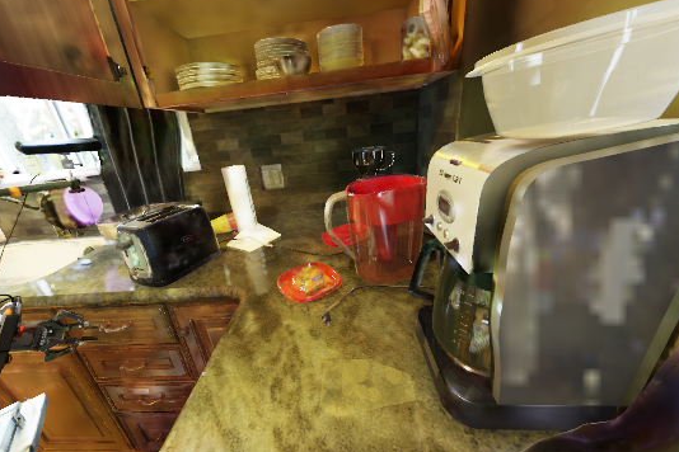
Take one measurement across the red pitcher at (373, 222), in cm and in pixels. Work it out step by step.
Real size ≈ 28.5 cm
Opposite edges: (369, 283), (377, 175)
Size in pixels = √((377 − 369)² + (283 − 175)²) = 108 px
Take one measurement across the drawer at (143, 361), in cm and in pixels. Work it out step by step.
Real size ≈ 36.6 cm
Opposite edges: (85, 363), (187, 360)
Size in pixels = √((187 − 85)² + (363 − 360)²) = 102 px
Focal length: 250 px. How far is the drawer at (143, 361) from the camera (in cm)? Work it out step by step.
Depth = focal length × real size ÷ size in pixels = 250 × 36.6 ÷ 102 = 89.7 cm
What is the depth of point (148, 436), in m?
1.010
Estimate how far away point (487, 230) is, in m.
0.252
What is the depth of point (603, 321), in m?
0.259
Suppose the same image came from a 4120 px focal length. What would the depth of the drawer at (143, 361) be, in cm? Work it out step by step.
Depth = focal length × real size ÷ size in pixels = 4120 × 36.6 ÷ 102 = 1478.4 cm
